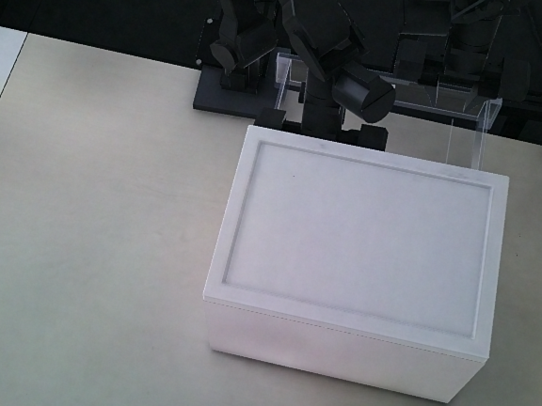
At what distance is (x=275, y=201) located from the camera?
109.2 cm

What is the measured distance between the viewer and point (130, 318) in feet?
4.138

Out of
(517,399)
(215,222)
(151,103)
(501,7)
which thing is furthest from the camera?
(151,103)

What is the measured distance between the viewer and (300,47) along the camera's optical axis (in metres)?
1.087

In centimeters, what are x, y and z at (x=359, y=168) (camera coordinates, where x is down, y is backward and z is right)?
(-4.5, -111.5, 11.6)

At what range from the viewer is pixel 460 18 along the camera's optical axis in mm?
1084

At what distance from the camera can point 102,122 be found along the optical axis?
140.5cm

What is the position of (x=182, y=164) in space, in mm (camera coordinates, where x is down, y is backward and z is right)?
(-62, -1374, -144)

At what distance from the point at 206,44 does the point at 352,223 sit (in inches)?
20.35

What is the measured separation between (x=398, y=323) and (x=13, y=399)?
0.568 m

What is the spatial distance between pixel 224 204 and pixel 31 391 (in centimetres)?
40.3

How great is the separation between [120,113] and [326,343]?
56.2 centimetres

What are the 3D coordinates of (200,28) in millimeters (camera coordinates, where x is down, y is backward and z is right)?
(-495, -2409, -199)

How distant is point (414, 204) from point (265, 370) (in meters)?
0.337

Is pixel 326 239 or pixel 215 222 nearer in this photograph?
pixel 326 239

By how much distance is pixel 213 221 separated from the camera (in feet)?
4.369

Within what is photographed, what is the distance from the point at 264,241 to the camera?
1068 mm

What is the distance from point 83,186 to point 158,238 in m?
0.154

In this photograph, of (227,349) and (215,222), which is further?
(215,222)

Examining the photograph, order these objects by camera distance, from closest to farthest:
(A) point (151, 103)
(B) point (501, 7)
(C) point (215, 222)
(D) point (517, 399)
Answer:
(B) point (501, 7) < (D) point (517, 399) < (C) point (215, 222) < (A) point (151, 103)

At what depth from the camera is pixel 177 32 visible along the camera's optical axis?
240.2 centimetres

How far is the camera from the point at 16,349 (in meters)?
1.237

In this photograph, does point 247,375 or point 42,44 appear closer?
point 247,375
